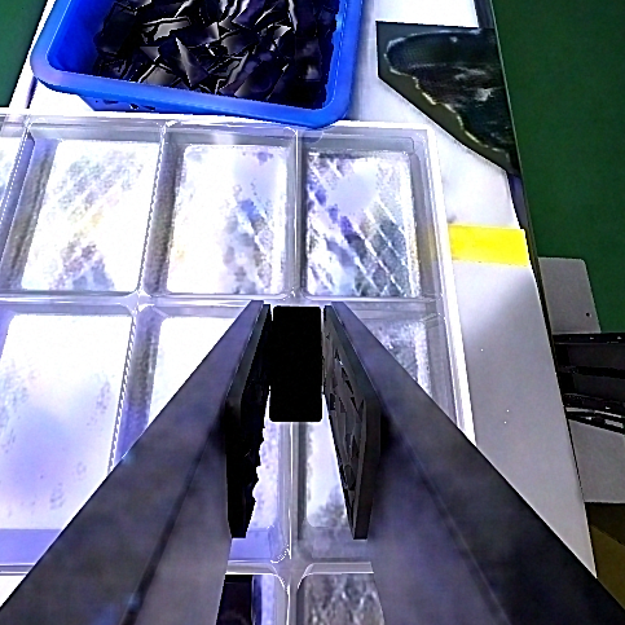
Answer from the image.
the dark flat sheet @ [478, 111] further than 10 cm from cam Yes
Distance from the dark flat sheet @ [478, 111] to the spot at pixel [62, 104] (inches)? 11.1 in
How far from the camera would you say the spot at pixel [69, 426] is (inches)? 4.3 in
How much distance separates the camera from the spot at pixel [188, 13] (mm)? 134 mm
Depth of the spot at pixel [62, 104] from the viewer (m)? 0.136 m
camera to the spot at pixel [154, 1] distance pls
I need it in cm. 13.3 cm
